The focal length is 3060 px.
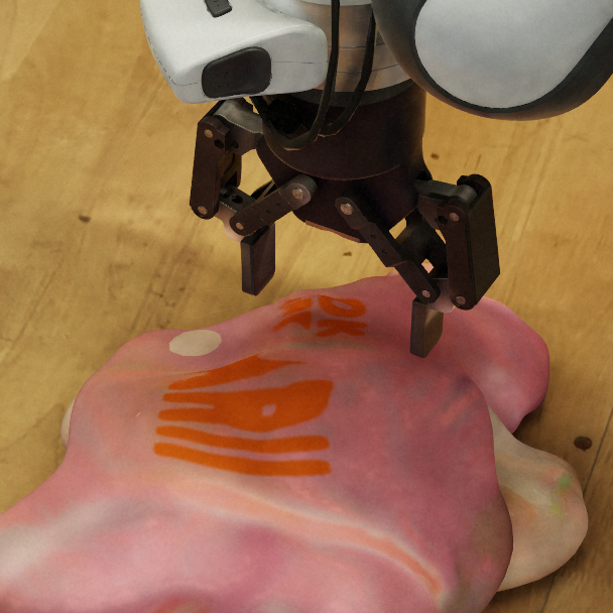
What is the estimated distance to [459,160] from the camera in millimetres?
1684

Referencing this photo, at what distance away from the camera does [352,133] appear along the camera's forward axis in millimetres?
1347

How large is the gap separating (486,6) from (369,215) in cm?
24.1

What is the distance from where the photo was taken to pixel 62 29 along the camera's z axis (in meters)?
1.759

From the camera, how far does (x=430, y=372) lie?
1456mm

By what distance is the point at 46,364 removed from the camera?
5.139 feet

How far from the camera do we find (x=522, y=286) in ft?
5.295

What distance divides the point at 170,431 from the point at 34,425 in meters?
0.135

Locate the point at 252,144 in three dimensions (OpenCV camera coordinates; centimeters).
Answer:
(-2.5, -7.5, 141.9)

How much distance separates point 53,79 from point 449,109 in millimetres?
224

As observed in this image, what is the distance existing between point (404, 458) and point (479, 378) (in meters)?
0.096

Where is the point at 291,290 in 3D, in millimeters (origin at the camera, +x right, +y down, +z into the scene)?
(-8, -8, 1608)

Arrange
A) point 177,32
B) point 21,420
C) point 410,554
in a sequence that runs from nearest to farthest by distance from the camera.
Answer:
point 177,32 → point 410,554 → point 21,420

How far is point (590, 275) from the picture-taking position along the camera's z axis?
162.1 cm

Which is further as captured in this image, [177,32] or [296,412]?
[296,412]

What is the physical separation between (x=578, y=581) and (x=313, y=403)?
0.514ft

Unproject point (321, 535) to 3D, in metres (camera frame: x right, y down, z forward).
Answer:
(0.007, 0.105, 1.404)

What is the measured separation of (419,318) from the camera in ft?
4.681

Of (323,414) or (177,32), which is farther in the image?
(323,414)

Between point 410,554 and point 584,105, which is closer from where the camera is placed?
point 410,554

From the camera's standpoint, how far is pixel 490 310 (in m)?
1.561

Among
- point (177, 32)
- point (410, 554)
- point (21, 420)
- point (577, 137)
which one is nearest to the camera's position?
point (177, 32)

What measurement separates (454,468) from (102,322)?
0.811 ft
